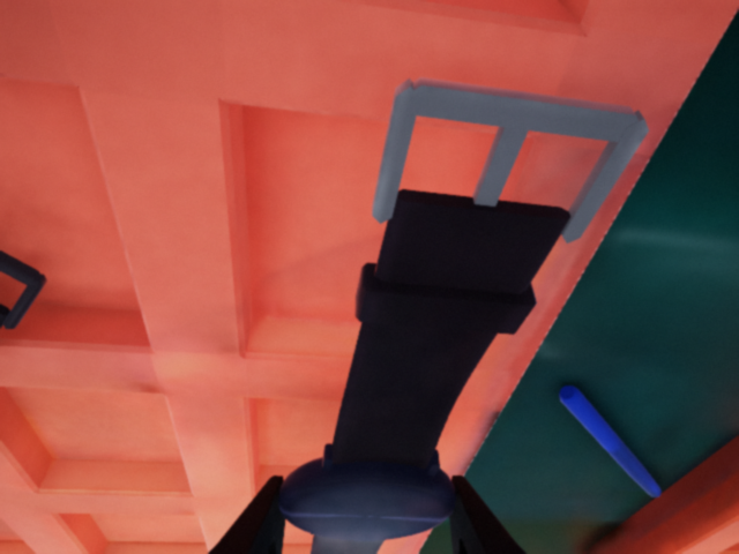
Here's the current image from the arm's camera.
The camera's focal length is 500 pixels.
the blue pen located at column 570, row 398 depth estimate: 18.4 centimeters
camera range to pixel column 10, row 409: 15.0 centimeters
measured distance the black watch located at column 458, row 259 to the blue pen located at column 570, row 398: 14.2 centimeters
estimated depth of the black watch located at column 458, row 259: 6.5 centimeters
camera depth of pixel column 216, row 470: 16.3 centimeters
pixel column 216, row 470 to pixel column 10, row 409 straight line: 6.4 centimeters
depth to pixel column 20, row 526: 19.0 centimeters
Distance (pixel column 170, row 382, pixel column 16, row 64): 8.0 centimeters
